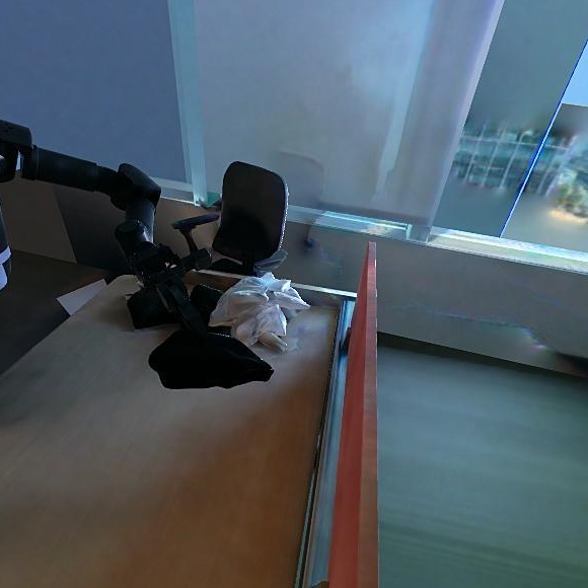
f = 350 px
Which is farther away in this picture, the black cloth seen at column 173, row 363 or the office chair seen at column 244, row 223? office chair
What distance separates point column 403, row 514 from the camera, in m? 1.45
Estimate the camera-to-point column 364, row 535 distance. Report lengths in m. 0.38
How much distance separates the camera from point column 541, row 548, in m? 1.37
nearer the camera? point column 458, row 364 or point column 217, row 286 point column 217, row 286
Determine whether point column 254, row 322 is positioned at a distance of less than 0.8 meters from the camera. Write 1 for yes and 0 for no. 0
